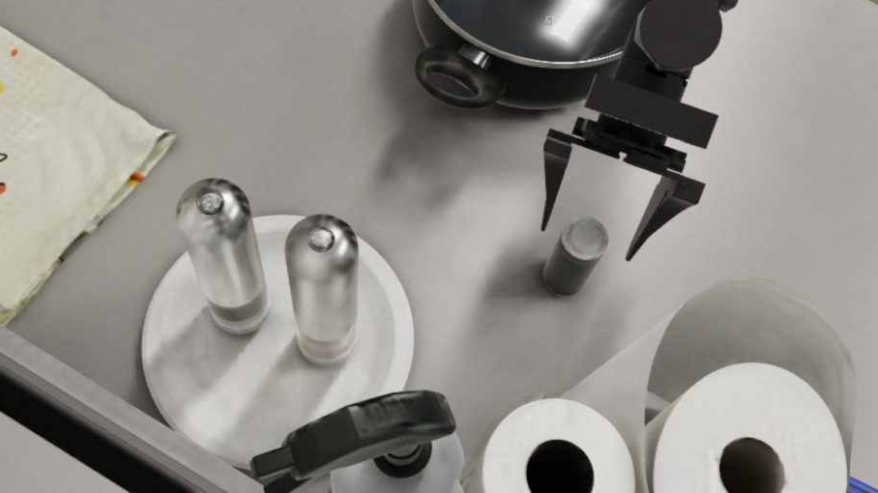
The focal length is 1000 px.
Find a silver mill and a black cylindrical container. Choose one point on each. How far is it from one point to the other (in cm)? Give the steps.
Silver mill: at (231, 319), depth ≈ 83.6 cm
Black cylindrical container: at (570, 282), depth ≈ 89.0 cm
Gap across the image ≈ 28.9 cm
Depth gap = 89.0 - 83.6 = 5.4 cm
Straight-line distance = √(gap across the image² + depth gap²) = √(28.9² + 5.4²) = 29.4 cm
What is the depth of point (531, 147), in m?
0.98
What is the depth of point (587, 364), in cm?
89.7
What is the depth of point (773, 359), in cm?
70.9
